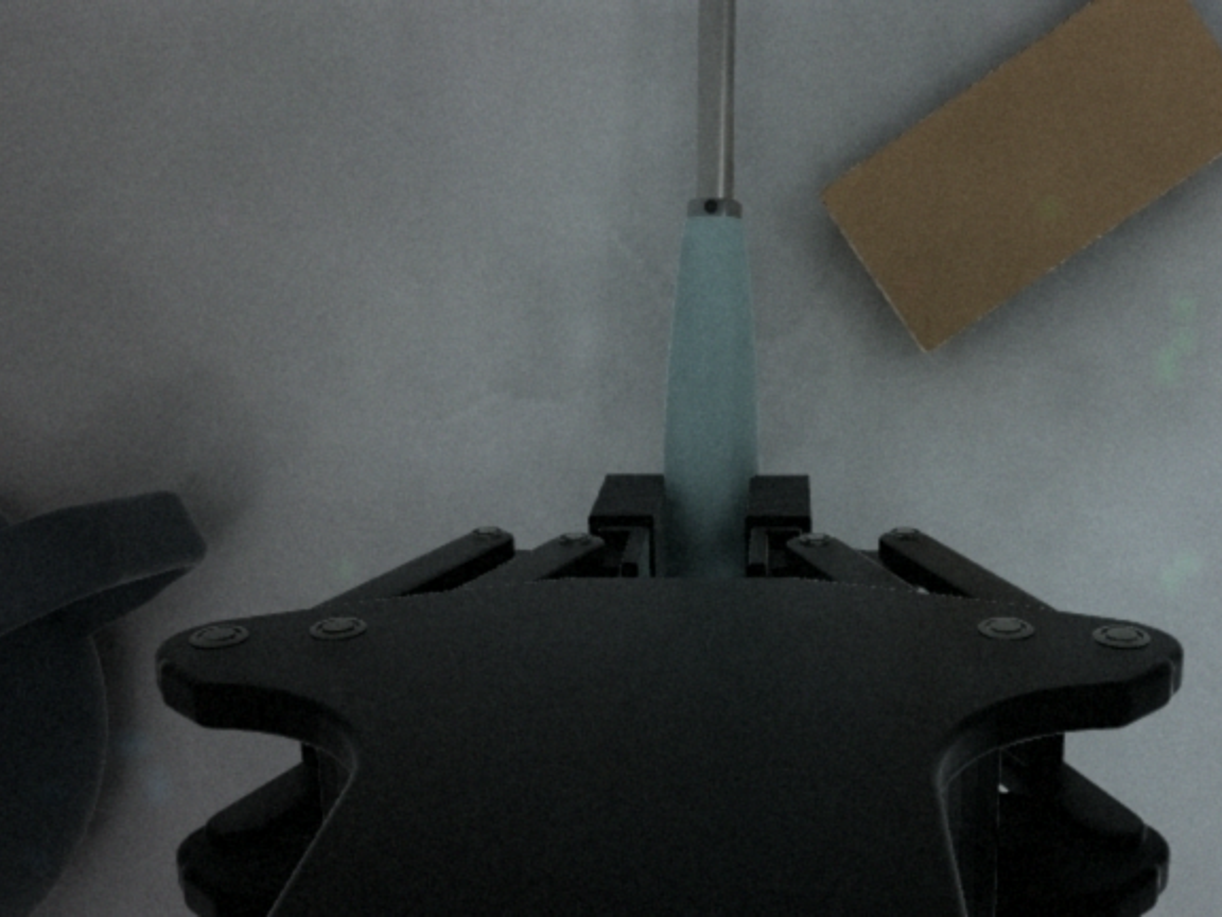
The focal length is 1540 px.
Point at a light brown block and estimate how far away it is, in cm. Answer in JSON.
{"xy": [1051, 107], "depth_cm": 22.4}
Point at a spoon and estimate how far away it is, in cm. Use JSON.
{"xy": [718, 502], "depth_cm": 19.8}
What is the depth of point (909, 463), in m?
0.26
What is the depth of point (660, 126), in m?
0.26
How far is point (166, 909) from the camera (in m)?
0.27
